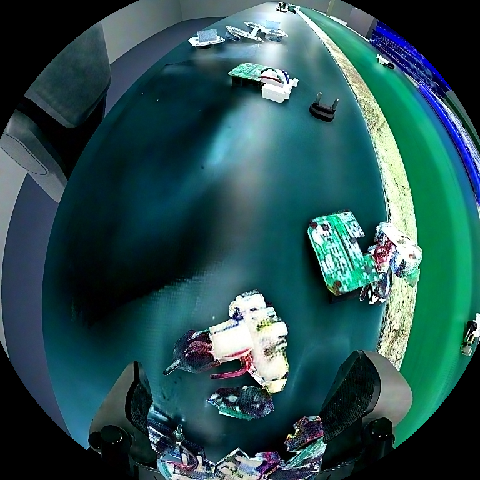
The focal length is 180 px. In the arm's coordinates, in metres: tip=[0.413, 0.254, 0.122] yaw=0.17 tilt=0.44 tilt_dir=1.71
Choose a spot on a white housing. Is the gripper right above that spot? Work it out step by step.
White housing: pixel (204, 42)
Going straight down, the gripper lands at: (241, 347)
Error right in the picture ≈ -0.061 m
Error up in the picture ≈ 0.414 m
Picture right, in the arm's axes = (cos(yaw), sin(yaw)) = (cos(0.17), sin(0.17)) = (0.986, 0.169)
Picture up, in the arm's axes = (-sin(yaw), cos(yaw)) = (-0.169, 0.986)
Move = error right × picture right + error up × picture up = -0.061 × (0.986, 0.169) + 0.414 × (-0.169, 0.986) = (-0.130, 0.398) m
New position = tip + move = (0.413, 0.254) + (-0.130, 0.398) = (0.283, 0.652) m
Distance to move = √((-0.130)² + 0.398²) = 0.419 m
Lined up (within 0.02 m)? 0.419 ≥ 0.02, so no
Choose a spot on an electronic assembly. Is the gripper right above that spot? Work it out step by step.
Electronic assembly: pixel (253, 317)
Going straight down, the gripper lands at: (241, 347)
Error right in the picture ≈ 0.007 m
Error up in the picture ≈ 0.027 m
Picture right, in the arm's axes = (cos(yaw), sin(yaw)) = (cos(0.17), sin(0.17)) = (0.986, 0.169)
Picture up, in the arm's axes = (-sin(yaw), cos(yaw)) = (-0.169, 0.986)
Move = error right × picture right + error up × picture up = 0.007 × (0.986, 0.169) + 0.027 × (-0.169, 0.986) = (0.002, 0.028) m
New position = tip + move = (0.413, 0.254) + (0.002, 0.028) = (0.415, 0.282) m
Distance to move = √(0.002² + 0.028²) = 0.028 m
Lined up (within 0.02 m)? 0.028 ≥ 0.02, so no
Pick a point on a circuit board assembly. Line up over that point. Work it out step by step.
Circuit board assembly: pixel (274, 80)
Going straight down, the gripper lands at: (241, 347)
Error right in the picture ≈ 0.036 m
Error up in the picture ≈ 0.240 m
Picture right, in the arm's axes = (cos(yaw), sin(yaw)) = (cos(0.17), sin(0.17)) = (0.986, 0.169)
Picture up, in the arm's axes = (-sin(yaw), cos(yaw)) = (-0.169, 0.986)
Move = error right × picture right + error up × picture up = 0.036 × (0.986, 0.169) + 0.240 × (-0.169, 0.986) = (-0.005, 0.243) m
New position = tip + move = (0.413, 0.254) + (-0.005, 0.243) = (0.408, 0.497) m
Distance to move = √((-0.005)² + 0.243²) = 0.243 m
Lined up to begin with (within 0.02 m)? 0.243 ≥ 0.02, so no
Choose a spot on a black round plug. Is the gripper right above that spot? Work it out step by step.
Black round plug: pixel (317, 109)
Going straight down, the gripper lands at: (241, 347)
Error right in the picture ≈ 0.081 m
Error up in the picture ≈ 0.212 m
Picture right, in the arm's axes = (cos(yaw), sin(yaw)) = (cos(0.17), sin(0.17)) = (0.986, 0.169)
Picture up, in the arm's axes = (-sin(yaw), cos(yaw)) = (-0.169, 0.986)
Move = error right × picture right + error up × picture up = 0.081 × (0.986, 0.169) + 0.212 × (-0.169, 0.986) = (0.044, 0.223) m
New position = tip + move = (0.413, 0.254) + (0.044, 0.223) = (0.457, 0.477) m
Distance to move = √(0.044² + 0.223²) = 0.227 m
Lined up (within 0.02 m)? 0.227 ≥ 0.02, so no
